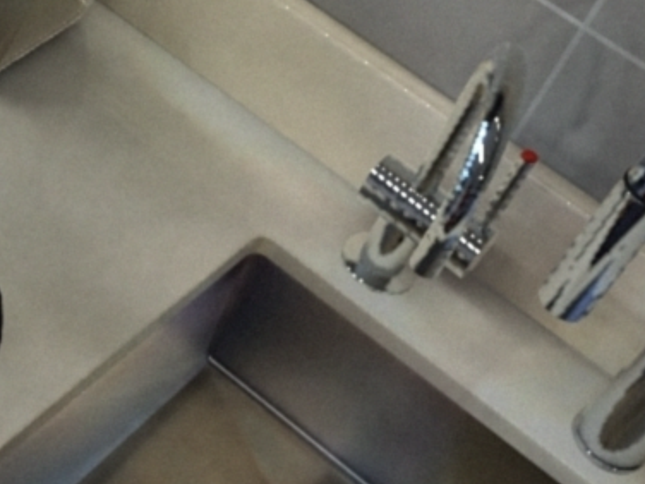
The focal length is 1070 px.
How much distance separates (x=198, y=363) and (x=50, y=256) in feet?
0.698

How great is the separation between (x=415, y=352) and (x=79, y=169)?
0.270 m

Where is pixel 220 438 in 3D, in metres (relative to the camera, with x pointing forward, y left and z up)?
(0.834, 0.080, -0.155)

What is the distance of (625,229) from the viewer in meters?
0.446

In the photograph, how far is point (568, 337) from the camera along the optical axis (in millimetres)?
795

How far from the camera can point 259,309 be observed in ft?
2.689

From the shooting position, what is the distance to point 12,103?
77.3cm

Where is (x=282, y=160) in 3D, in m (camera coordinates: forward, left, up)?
(0.830, 0.032, 0.063)

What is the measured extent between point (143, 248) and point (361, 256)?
0.524 feet

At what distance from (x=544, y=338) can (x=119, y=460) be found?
1.070 ft

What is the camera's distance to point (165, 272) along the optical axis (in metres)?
0.716

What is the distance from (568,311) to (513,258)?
30.9 centimetres

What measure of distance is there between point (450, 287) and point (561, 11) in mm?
212

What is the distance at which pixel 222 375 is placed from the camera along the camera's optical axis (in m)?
0.872

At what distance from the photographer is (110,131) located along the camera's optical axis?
78.9 centimetres

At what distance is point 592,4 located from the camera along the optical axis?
27.06 inches

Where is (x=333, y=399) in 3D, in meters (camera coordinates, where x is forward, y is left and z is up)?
(0.824, -0.008, -0.121)

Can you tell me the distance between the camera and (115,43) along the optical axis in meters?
0.857
